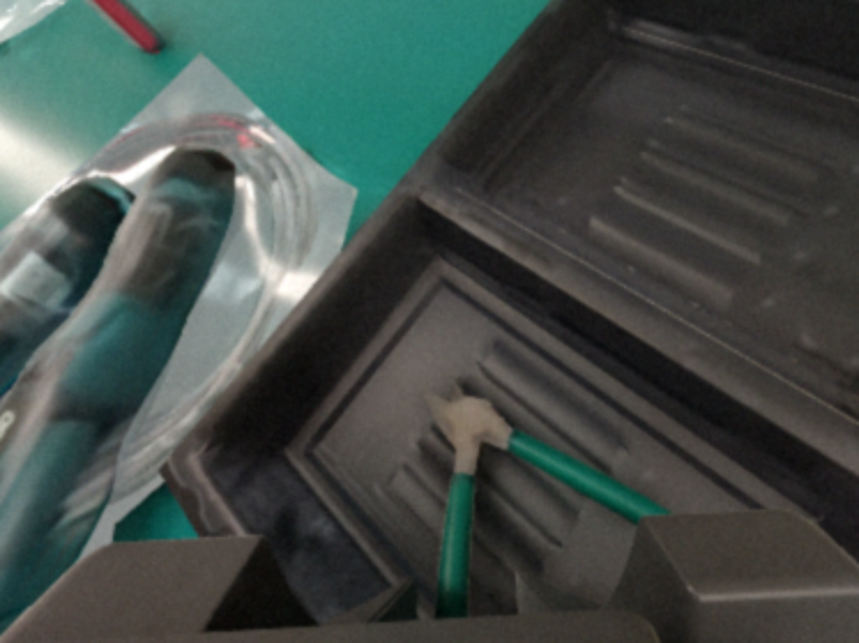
the green handled side cutters at pixel column 473, row 413 separation from fingertips - 6 cm
measured fingertip distance to the teal electric screwdriver at pixel column 67, row 422 - 19 cm
the point at column 351, row 19 depth value - 32 cm
jaw alignment to the point at column 272, row 86 - left 14 cm and up 20 cm
lateral correction for the point at column 351, row 19 - left
up-down alignment to the point at column 351, row 19, tool frame - up 25 cm
